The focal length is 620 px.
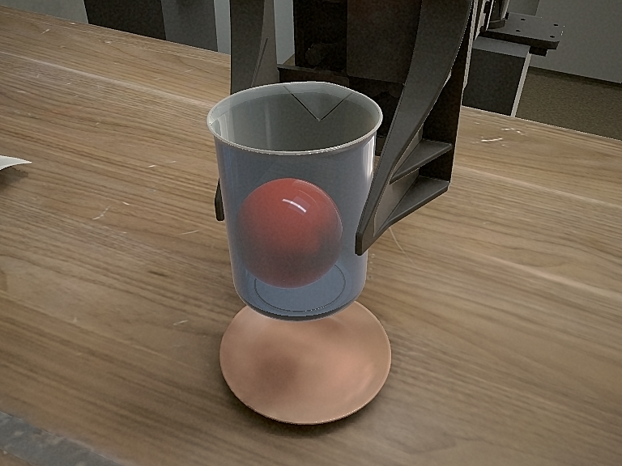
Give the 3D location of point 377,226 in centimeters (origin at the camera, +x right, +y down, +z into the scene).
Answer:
(3.1, -0.3, 28.4)

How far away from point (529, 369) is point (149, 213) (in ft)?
0.961

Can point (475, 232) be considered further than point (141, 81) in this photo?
No

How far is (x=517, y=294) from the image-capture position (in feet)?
1.363

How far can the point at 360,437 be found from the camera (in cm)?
33.1

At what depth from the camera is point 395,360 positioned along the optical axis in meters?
0.371

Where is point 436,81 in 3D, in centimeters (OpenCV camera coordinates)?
(5.6, -6.8, 27.4)

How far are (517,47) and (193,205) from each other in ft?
1.531

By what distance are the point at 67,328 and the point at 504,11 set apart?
626 millimetres

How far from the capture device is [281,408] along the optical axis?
33.5 centimetres

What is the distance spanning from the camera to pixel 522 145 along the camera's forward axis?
562 millimetres

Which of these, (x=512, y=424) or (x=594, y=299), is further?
(x=594, y=299)

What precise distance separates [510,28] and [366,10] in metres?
0.524

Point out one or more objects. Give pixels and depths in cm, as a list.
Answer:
- translucent blue measuring cup [274,147]: 31.2 cm

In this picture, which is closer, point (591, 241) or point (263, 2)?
point (263, 2)

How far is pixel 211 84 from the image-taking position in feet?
2.099

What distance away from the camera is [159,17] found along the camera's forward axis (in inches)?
34.76

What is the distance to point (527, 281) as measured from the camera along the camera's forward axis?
16.74 inches
